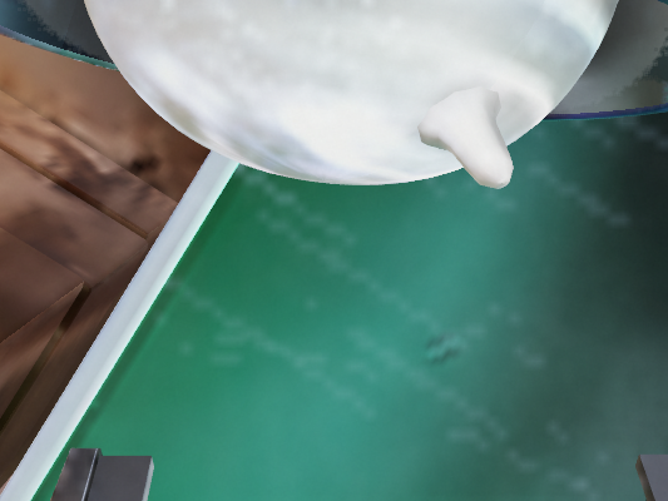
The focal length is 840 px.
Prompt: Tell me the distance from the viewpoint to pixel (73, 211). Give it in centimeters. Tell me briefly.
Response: The scene depth at pixel (73, 211) is 77.0 cm.

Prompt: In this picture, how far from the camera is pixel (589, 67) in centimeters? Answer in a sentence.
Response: As far as I can tell, pixel (589, 67) is 17.3 cm from the camera.

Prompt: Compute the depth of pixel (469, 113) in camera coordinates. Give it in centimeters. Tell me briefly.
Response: The camera sees pixel (469, 113) at a depth of 12.0 cm.

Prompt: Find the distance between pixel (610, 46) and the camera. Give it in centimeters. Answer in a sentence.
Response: From where the picture was taken, pixel (610, 46) is about 16.7 cm away.

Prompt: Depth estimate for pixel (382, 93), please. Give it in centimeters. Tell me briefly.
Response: The scene depth at pixel (382, 93) is 11.7 cm.

